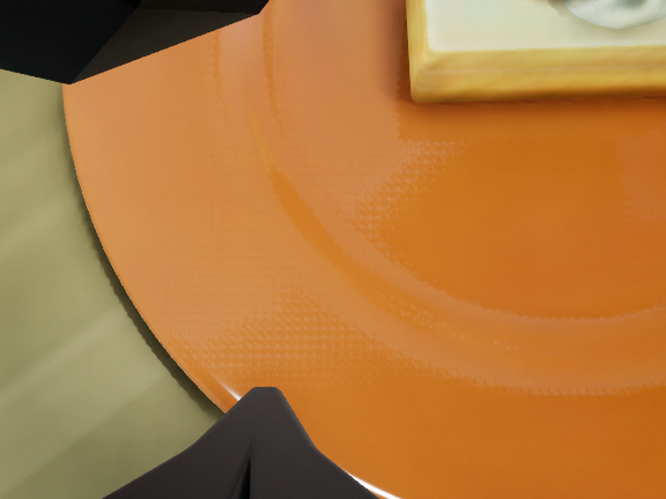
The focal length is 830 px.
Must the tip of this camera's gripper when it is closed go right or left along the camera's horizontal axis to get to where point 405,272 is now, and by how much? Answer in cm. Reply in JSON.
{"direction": "right", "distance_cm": 2.6}

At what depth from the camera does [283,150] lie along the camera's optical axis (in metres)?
0.186

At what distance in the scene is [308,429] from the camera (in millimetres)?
163

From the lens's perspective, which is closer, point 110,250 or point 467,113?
point 110,250

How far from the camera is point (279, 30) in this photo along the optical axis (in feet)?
0.632

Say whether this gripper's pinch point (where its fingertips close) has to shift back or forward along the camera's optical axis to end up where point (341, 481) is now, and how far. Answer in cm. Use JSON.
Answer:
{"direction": "back", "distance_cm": 4.8}

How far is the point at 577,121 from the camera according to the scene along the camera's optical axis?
19.0cm

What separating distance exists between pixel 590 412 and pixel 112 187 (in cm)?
10.8

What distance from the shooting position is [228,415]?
11.0cm

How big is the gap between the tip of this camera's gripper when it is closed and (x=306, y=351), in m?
0.038

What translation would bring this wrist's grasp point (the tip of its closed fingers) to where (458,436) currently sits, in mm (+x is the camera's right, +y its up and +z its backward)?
(36, -10, -34)

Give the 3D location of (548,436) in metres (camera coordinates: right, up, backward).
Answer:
(0.043, -0.037, -0.167)

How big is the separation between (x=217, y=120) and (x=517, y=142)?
68 mm

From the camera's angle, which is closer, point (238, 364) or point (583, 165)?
point (238, 364)

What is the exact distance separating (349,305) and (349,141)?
1.54 inches

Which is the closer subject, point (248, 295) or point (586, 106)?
point (248, 295)

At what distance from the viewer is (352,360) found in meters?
0.169

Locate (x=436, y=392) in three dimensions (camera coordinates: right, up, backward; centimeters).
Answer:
(2.1, -2.9, -16.9)

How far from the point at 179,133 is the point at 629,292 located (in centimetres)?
10.4

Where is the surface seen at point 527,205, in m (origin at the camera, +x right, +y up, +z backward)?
(0.043, 0.010, -0.186)

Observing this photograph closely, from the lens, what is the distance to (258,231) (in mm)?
176

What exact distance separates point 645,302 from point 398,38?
0.266 feet

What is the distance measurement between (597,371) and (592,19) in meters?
0.071

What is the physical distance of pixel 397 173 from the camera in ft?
0.613

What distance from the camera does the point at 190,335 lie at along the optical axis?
16.6cm
